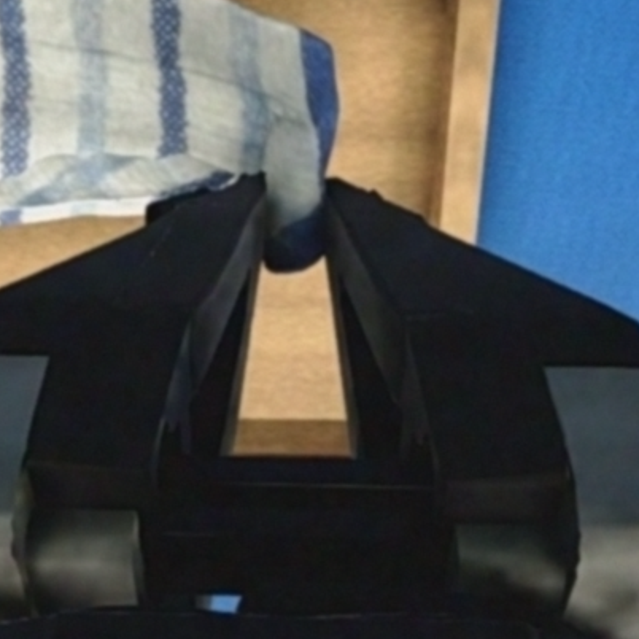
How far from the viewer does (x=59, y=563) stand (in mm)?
83

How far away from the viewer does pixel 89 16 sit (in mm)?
161

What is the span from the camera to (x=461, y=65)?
187mm

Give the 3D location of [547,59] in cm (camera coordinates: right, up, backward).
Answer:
(5.3, 6.0, -21.1)

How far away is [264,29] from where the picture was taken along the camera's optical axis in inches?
6.32

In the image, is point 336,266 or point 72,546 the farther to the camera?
point 336,266

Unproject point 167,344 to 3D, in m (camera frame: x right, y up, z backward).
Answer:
(-0.015, -0.002, -0.092)

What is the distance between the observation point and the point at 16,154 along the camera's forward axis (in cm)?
17.0

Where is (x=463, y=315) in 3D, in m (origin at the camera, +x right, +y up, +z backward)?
(0.015, 0.001, -0.096)

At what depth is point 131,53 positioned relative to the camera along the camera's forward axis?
0.165 metres

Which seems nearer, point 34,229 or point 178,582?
point 178,582

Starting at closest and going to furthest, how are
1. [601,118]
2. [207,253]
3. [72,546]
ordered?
[72,546] < [207,253] < [601,118]

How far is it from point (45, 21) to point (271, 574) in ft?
0.374

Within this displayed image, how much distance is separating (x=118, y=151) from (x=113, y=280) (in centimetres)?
7.5

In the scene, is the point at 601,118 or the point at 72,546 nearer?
the point at 72,546

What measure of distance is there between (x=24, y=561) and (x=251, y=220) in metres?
0.072

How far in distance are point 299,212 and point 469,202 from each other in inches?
2.36

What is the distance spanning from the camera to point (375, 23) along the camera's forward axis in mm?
199

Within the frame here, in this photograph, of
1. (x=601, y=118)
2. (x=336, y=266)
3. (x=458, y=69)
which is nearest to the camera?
(x=336, y=266)

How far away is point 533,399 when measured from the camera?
0.288 feet

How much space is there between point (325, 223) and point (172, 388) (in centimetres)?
7.0

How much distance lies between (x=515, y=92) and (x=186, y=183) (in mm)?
87

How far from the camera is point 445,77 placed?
0.198 metres
